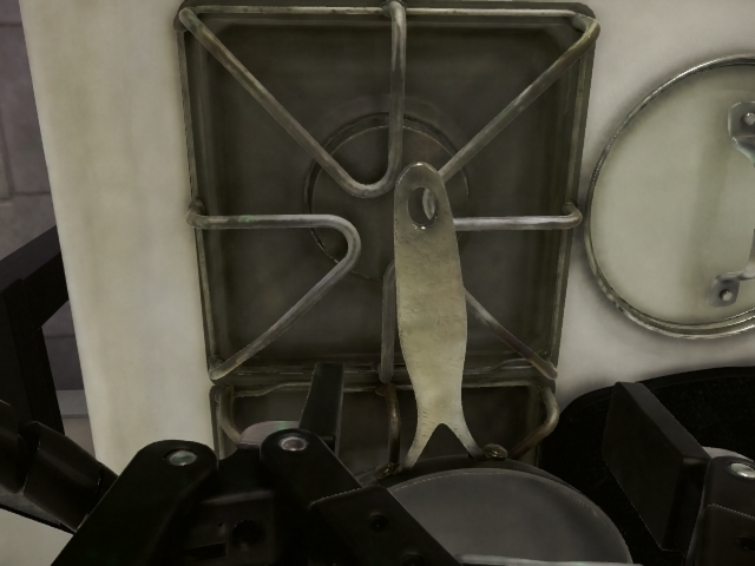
Please report the up or down distance, in the wrist camera image, between the gripper's pointing line and the grey frying pan located at column 526, row 507.
1: 6.8 inches up
2: 6.8 inches down
Answer: 2
How far left/right must the TCP travel to sit in line with point column 294, row 203?
1: 2.8 inches to the right
2: 2.8 inches to the left
Answer: 2
camera image wise should i go up or down to be aiming at the grate located at column 591, row 32
1: up
2: down
Answer: 1
What's the remaining forward stroke to the grey frying pan located at column 526, row 507?
1: 7.4 inches
2: 15.7 inches
Answer: 1
Along the gripper's pointing direction, how far is the fingertip plane from the grate located at column 591, row 32?
1: 7.0 inches
2: 10.0 inches
Answer: 1
My fingers vs the grate located at column 591, row 32: how far apart, left to right?
1: 3.2 inches to the right
2: 3.2 inches to the left
Answer: 1
